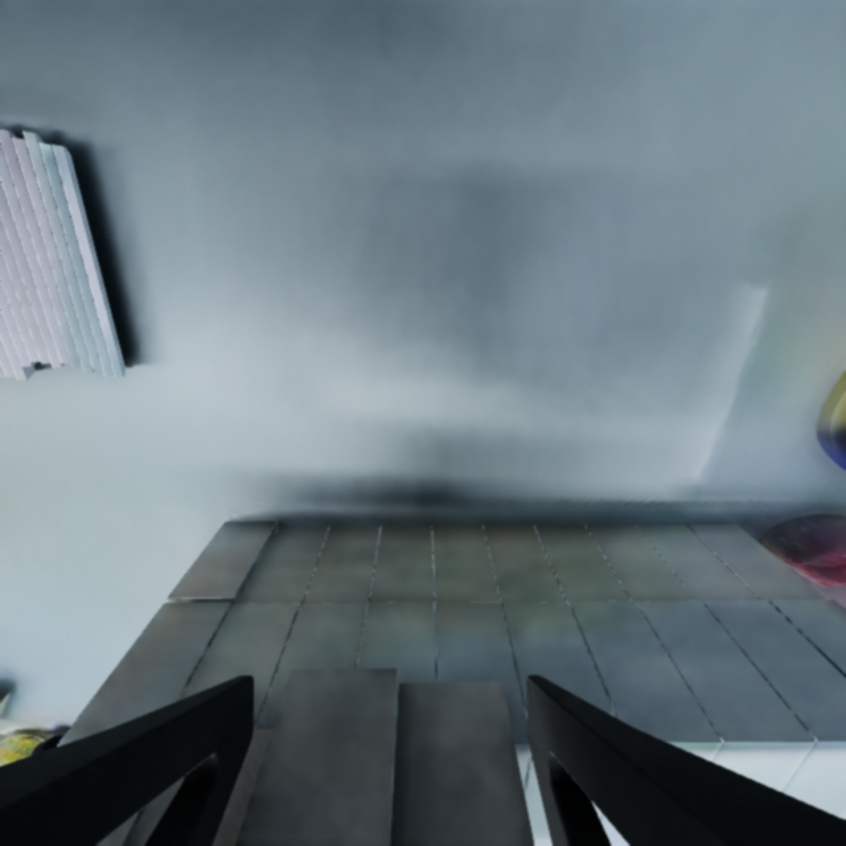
Operator: Along the approach axis only, how far from the fingertips to the packed box at (694, 651)? Roughly is fine. Tell me briefly.
Robot: Close to 0.05m.
Operator: Along the approach axis only, how far from the fingertips to the point at (615, 428)? Roughly is fine. Tell me briefly.
Robot: Close to 0.10m.
Operator: Along the approach axis only, how far from the fingertips to the point at (479, 139)? Roughly is fine. Tell me briefly.
Robot: Close to 0.05m.
Operator: Along the approach axis only, how far from the fingertips to the point at (426, 292)? Roughly is fine. Tell me briefly.
Robot: Close to 0.07m.
Operator: Move the end effector until it points at the point at (479, 139) — how far in each direction, sideways and vertical? Roughly is fine. Answer in a sentence.
Robot: The offset is 0.03m right and 0.17m up.
Operator: In the gripper's frame of reference, is the point at (426, 292) up or down from the jaws' axis, and how much? Roughly is fine. Answer in a sentence.
Robot: Move 0.12m up.
Operator: Which way and how far, horizontally and vertically, to line the fingers up with the point at (615, 428)? Roughly is fine. Tell me briefly.
Robot: Approximately 0.10m right and 0.06m up.
Operator: Looking at the image, how far left or right of the fingertips is the packed box at (694, 651)? Roughly is fine. Tell me briefly.
Robot: Maybe 0.11m right.
